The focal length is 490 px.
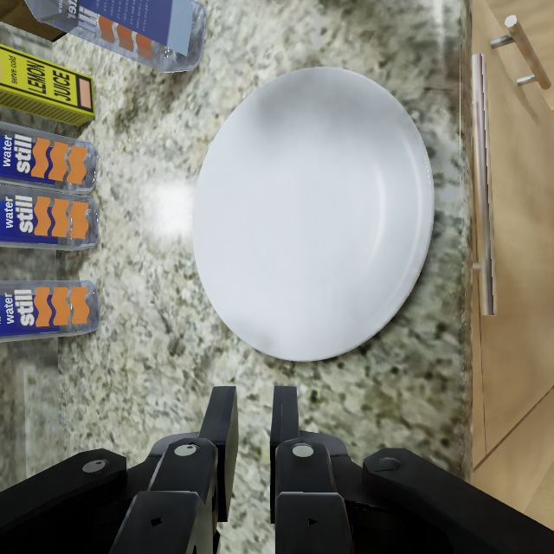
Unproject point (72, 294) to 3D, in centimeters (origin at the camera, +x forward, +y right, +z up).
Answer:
(53.3, -22.4, -1.9)

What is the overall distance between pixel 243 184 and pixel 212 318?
12.6cm

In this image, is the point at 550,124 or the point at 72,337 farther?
the point at 550,124

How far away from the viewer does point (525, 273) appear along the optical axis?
0.61 meters

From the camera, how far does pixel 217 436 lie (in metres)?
0.12

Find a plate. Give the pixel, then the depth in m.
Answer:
(271, 187), 0.400 m

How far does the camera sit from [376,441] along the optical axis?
34.8 cm

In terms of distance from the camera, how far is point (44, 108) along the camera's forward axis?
536 millimetres

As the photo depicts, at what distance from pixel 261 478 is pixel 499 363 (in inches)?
10.50

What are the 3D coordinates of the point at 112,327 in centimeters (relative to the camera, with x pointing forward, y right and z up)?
(54.6, -18.4, -5.7)

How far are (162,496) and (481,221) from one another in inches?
13.64

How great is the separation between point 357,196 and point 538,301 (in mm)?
455

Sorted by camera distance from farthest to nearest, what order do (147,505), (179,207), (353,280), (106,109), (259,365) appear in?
(106,109), (179,207), (259,365), (353,280), (147,505)

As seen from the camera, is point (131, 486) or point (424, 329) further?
point (424, 329)

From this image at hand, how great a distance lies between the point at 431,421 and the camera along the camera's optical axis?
0.32 metres

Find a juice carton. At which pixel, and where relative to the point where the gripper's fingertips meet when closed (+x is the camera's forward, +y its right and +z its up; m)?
[72,105], offset (0.391, -0.223, 0.237)

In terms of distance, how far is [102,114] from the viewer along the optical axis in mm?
561

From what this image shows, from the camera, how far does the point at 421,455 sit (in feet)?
1.07

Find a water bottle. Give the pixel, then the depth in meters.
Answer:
(18, 303), 0.486 meters

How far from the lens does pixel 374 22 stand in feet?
1.15
